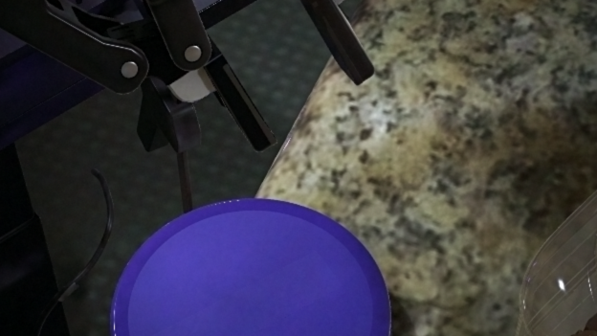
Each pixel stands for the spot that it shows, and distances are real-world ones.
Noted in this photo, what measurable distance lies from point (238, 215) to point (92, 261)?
2.067 ft

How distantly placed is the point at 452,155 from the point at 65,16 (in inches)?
10.95

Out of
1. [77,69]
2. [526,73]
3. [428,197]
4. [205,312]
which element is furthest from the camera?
[526,73]

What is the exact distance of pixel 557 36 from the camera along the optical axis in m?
0.678

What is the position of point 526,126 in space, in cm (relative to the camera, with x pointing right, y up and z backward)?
(10.6, 1.9, -64.4)

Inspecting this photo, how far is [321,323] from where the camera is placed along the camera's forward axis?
55.5 centimetres

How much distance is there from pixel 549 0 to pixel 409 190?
0.458ft

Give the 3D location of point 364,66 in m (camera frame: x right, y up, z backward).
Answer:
(0.021, 0.031, -0.430)

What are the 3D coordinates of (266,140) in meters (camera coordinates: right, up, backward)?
(-0.010, 0.009, -0.431)

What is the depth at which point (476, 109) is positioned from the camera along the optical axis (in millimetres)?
651

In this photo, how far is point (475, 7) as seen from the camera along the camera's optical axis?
691 millimetres

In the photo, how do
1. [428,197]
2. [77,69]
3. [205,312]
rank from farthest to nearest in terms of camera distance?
[428,197], [205,312], [77,69]

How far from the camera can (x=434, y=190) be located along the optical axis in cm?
62.3

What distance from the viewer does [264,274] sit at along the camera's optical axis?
1.868 ft

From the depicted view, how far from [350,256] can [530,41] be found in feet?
0.552

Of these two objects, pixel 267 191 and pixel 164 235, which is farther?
pixel 267 191

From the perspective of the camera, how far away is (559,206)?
617mm

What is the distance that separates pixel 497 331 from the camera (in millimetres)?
578

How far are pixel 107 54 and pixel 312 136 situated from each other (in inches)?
9.84

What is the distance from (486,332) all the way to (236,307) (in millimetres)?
105

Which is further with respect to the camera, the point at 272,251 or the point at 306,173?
the point at 306,173

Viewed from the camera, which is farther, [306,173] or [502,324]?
[306,173]

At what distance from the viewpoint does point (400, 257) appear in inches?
23.65
